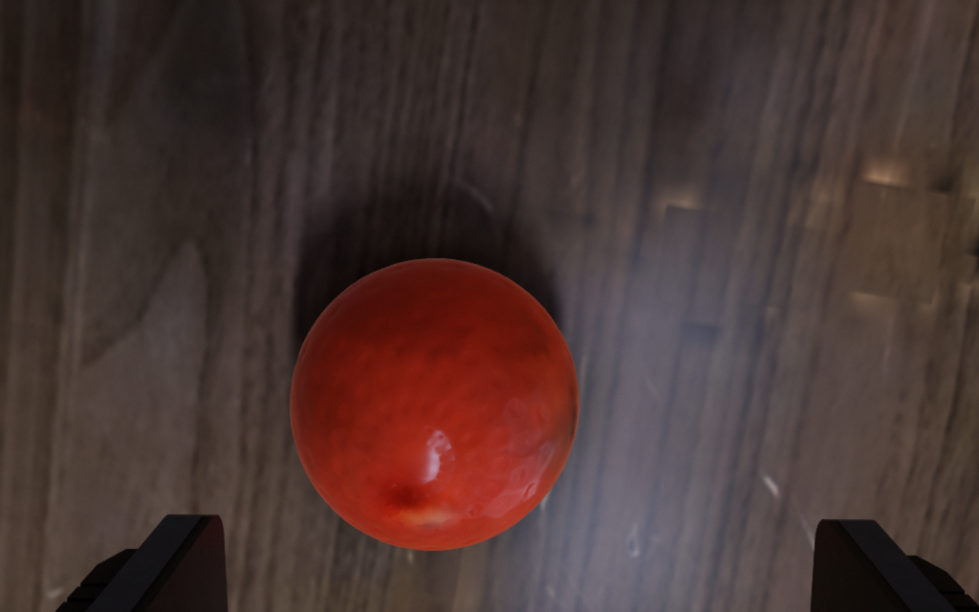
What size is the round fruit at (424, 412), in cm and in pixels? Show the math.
Actual size: about 5.7 cm
Edge pixels: (330, 507), (537, 300)
Size in the image = sqrt((537 - 330)^2 + (507 - 300)^2) = 293 px
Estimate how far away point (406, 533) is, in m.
0.192
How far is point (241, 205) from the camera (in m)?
0.233
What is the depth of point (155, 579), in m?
0.122
